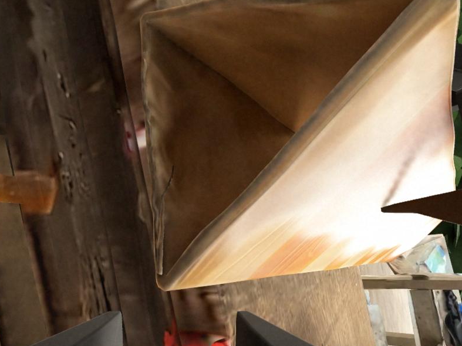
tool tip to the orange tape scrap at x=1, y=187 along axis (centimeters):
15.4
left/right shift for the orange tape scrap at x=1, y=187 (centimeters):
left by 13.0
the spot at x=3, y=309 lateral side relative to the gripper:
left
sideways alignment to the spot at x=307, y=16 (centimeters):
right by 4.7
the spot at x=3, y=309 depth along approach from the jaw tips (centimeters):
24.5
the orange tape scrap at x=1, y=187 vertical alignment error from the tool axis, hand camera (centimeters):
up by 0.8
fingertip plane to the spot at x=307, y=16 (centimeters):
6.3
